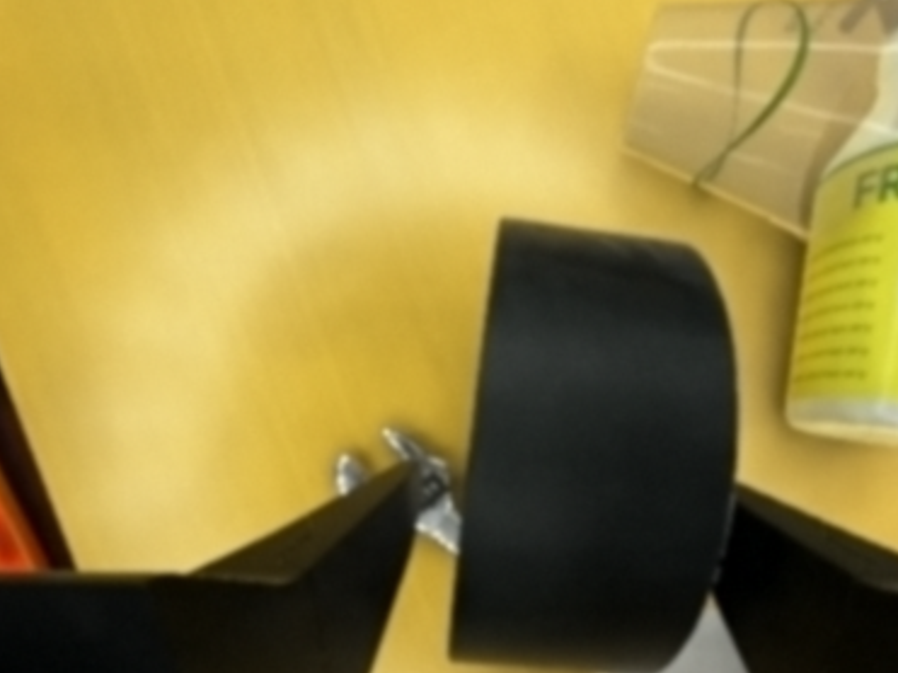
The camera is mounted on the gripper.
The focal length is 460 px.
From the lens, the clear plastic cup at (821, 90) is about 16.0 cm away.
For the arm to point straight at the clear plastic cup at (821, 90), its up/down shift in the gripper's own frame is 10.3 cm up.
